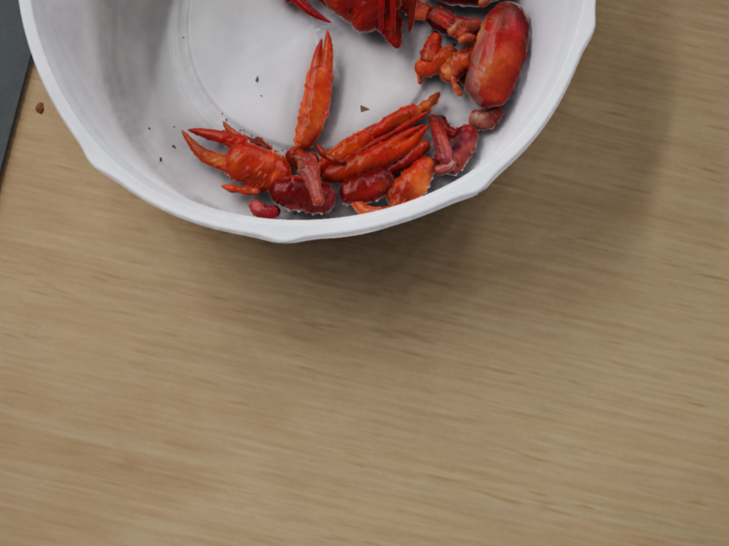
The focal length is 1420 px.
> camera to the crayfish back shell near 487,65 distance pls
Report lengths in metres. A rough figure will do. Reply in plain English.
Estimated at 0.62 m.
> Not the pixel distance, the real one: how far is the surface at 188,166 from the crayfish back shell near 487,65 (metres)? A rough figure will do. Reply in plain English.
I'd say 0.14 m.
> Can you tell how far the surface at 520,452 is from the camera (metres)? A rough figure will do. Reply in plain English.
0.62 m or so.
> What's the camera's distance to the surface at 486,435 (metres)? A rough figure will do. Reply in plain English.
About 0.62 m from the camera.
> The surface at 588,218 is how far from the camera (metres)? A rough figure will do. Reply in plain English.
Depth: 0.64 m.
